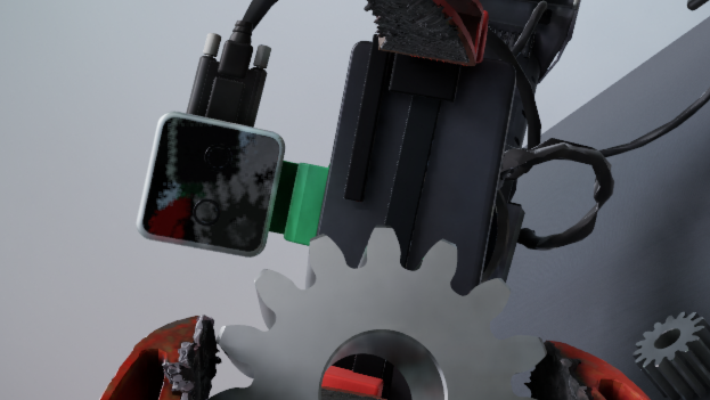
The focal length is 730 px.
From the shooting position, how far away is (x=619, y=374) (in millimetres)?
94

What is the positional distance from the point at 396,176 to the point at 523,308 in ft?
1.483

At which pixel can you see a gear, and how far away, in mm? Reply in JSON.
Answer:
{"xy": [331, 310], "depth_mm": 91}

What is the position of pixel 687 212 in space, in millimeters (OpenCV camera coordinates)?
(255, 9, 569)

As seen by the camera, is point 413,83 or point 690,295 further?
point 690,295

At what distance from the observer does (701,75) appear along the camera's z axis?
2.718 ft

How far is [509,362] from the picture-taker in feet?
0.298

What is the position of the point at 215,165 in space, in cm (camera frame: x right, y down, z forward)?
(-4.5, -1.1, 23.0)

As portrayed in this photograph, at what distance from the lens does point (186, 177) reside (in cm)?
22.9

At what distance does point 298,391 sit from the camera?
8.8cm

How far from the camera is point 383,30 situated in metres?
0.178

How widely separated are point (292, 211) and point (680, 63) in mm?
837

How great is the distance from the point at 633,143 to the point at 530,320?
17.4cm

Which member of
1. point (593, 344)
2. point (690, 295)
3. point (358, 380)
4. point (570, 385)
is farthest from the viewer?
point (593, 344)

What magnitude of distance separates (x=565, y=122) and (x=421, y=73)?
946 millimetres

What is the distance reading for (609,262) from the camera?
0.595 m

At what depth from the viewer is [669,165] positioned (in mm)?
674
